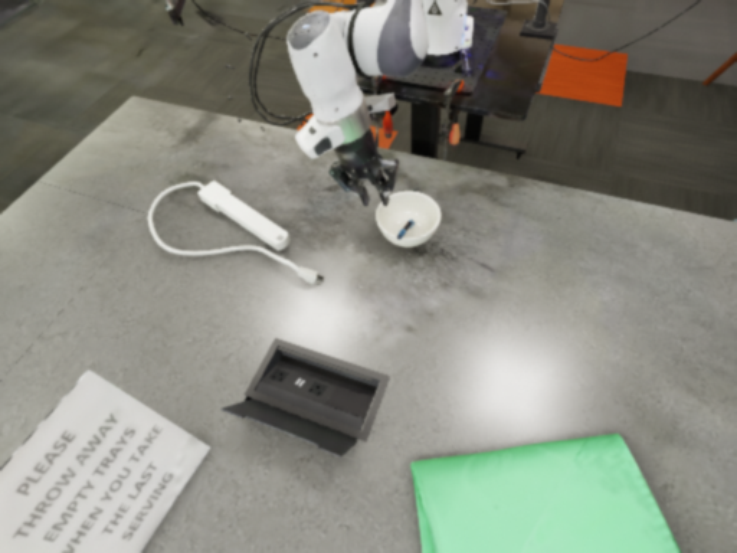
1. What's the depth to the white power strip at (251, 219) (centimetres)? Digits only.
94.9
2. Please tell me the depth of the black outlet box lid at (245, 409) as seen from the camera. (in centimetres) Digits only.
69.0
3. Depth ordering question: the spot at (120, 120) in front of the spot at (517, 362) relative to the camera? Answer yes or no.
no
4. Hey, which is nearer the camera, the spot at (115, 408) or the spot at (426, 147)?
spot at (115, 408)
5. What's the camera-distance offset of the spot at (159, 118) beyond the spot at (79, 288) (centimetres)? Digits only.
32.1
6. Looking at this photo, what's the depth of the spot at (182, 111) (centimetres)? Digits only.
124.4
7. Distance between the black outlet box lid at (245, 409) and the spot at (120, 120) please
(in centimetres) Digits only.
99.4
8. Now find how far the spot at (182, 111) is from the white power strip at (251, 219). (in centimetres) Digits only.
53.1
